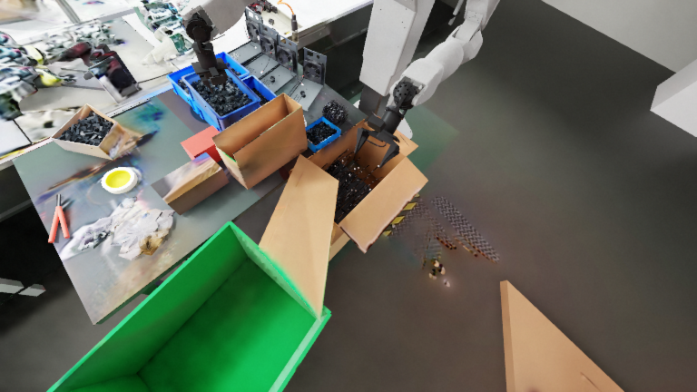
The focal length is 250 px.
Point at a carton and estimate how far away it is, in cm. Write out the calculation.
Position in the image: (182, 196)
Opposite edges: (179, 167), (202, 200)
Apparent span = sqrt((202 - 179)^2 + (200 - 167)^2) = 40 px
True span ≈ 13.4 cm
Distance from the camera = focal length * true span / apparent span = 250 * 13.4 / 40 = 83.8 cm
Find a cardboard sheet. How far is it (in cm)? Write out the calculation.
Position in the image: (305, 214)
Opposite edges: (264, 232), (331, 240)
Apparent span = sqrt((331 - 264)^2 + (240 - 232)^2) = 67 px
True span ≈ 23.1 cm
Distance from the camera = focal length * true span / apparent span = 250 * 23.1 / 67 = 86.2 cm
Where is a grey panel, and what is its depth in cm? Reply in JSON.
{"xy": [268, 41], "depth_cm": 123.2}
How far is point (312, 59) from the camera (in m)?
1.192
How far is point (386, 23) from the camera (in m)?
1.008
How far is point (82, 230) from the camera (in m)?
0.818
